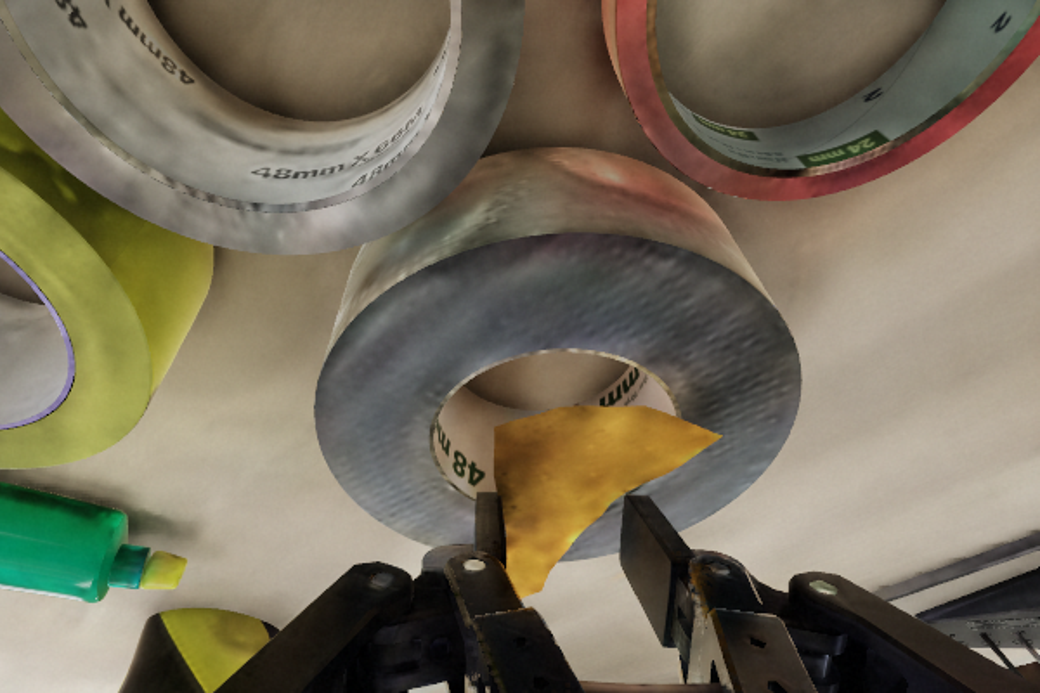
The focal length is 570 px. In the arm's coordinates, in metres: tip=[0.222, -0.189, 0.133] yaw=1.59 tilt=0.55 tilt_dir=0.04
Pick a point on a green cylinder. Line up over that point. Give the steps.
Green cylinder: pixel (4, 543)
Where the gripper would land: (539, 365)
Offset right in the image ≈ -0.218 m
Offset up in the image ≈ -0.085 m
Image right, in the arm's axes = (cos(yaw), sin(yaw)) = (cos(1.59), sin(1.59)) = (-0.019, 1.000)
Image up, in the arm's axes = (-sin(yaw), cos(yaw)) = (-1.000, -0.019)
Move = offset right × image right + offset up × image up = -0.218 × (-0.019, 1.000) + (-0.085) × (-1.000, -0.019) = (0.089, -0.216) m
Goal = tip + move = (0.222, -0.189) + (0.089, -0.216) = (0.311, -0.405) m
Length of the move = √(0.089² + (-0.216)²) = 0.234 m
Already lined up (within 0.02 m)? 0.234 ≥ 0.02, so no
